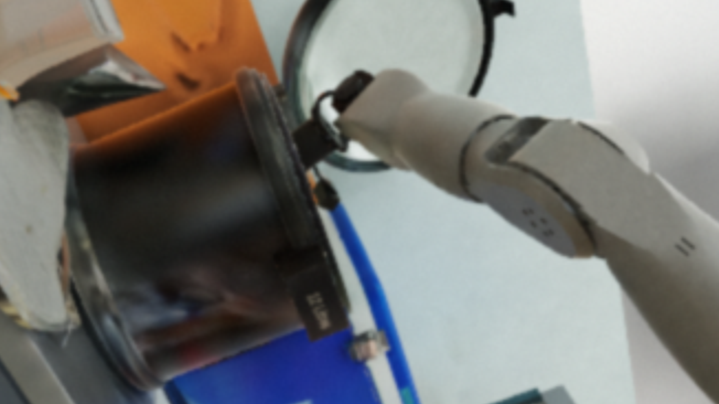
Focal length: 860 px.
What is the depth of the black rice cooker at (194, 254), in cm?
116.3
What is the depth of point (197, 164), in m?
1.082
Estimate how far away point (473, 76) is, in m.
1.486
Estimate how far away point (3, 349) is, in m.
0.890
